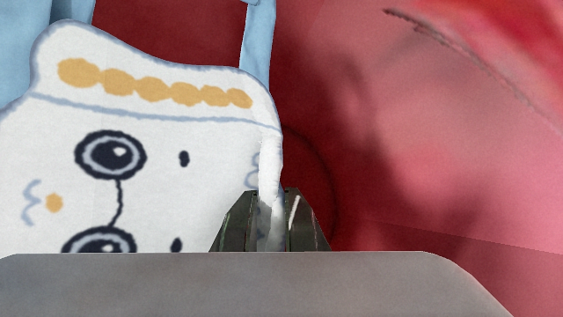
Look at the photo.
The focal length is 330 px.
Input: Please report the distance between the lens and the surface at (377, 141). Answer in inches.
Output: approximately 12.4 inches
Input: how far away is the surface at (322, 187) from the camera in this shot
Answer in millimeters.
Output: approximately 415 millimeters
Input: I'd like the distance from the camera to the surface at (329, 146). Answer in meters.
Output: approximately 0.389 meters
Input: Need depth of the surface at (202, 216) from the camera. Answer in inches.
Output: approximately 4.7 inches
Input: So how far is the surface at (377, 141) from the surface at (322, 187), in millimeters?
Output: approximately 121 millimeters
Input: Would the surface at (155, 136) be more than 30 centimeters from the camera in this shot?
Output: no
